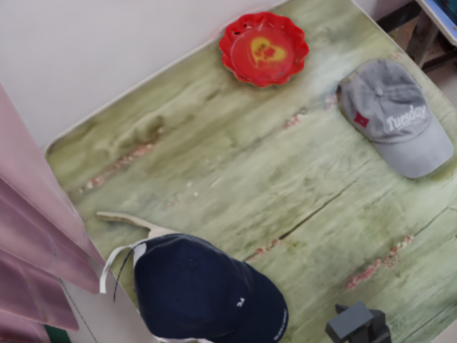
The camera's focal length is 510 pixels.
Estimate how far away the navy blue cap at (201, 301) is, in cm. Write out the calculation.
Physical size ≈ 16.3 cm
Opposite edges: (194, 338), (214, 246)
Size in the image = √((214 - 194)² + (338 - 246)²) = 94 px
Distance = focal length × physical size / size in the image = 510 × 16.3 / 94 = 88.4 cm
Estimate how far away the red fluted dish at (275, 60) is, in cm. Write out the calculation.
Physical size ≈ 18.6 cm
Opposite edges: (222, 56), (306, 42)
Size in the image = √((306 - 222)² + (56 - 42)²) = 85 px
Distance = focal length × physical size / size in the image = 510 × 18.6 / 85 = 111.6 cm
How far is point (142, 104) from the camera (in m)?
1.064
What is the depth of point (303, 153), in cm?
103.6
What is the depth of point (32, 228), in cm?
93.6
